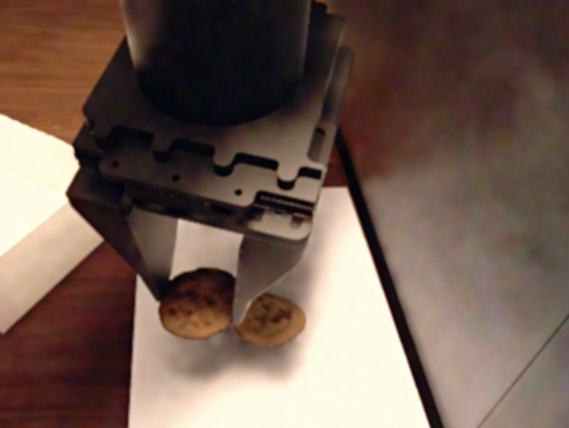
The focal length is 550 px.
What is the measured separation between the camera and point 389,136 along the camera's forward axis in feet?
1.120

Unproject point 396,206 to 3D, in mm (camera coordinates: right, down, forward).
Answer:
(66, -4, 331)

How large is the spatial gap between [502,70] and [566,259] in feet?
0.261

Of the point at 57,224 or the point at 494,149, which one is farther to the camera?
the point at 57,224

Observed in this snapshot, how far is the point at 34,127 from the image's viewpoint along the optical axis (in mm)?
421

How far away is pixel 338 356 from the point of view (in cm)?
30.4

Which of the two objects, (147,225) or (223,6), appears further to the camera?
(147,225)

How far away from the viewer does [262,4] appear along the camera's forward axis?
0.457 feet

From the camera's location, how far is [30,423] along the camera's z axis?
256 mm

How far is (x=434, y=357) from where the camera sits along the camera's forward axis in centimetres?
28.4

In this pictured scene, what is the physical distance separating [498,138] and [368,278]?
0.144 m

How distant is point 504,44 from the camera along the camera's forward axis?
0.222 m

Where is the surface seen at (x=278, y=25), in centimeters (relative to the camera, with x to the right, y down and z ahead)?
(-0.2, -5.1, 14.8)

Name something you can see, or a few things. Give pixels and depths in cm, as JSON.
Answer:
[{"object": "round cookie", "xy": [199, 288], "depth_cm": 24.7}]

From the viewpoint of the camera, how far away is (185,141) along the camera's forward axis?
169 mm

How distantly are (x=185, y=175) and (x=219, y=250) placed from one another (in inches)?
7.29

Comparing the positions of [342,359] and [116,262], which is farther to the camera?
[116,262]

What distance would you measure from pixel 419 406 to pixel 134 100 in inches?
8.37
